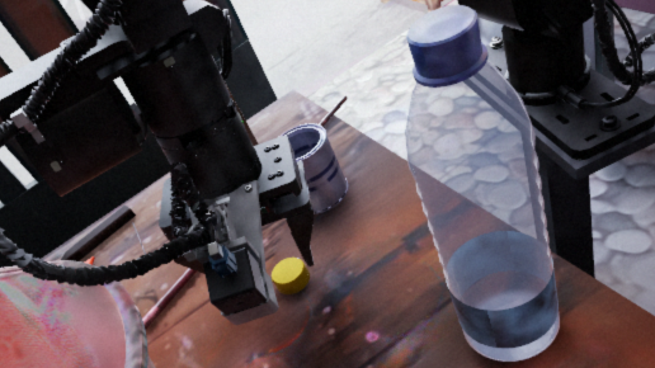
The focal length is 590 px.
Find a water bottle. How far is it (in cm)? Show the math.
Pixel: (477, 253)
Edges: (431, 233), (543, 198)
Span in pixels = √((543 − 431)² + (233 − 198)²) = 117 px
True span ≈ 5.9 cm
Distance = focal length × true span ÷ span in pixels = 590 × 5.9 ÷ 117 = 29.8 cm
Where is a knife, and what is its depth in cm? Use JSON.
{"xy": [102, 231], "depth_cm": 66.6}
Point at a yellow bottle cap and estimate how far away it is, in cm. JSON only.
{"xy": [290, 272], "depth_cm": 50.2}
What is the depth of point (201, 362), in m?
0.49
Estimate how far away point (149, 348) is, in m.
0.53
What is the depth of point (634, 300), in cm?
115.7
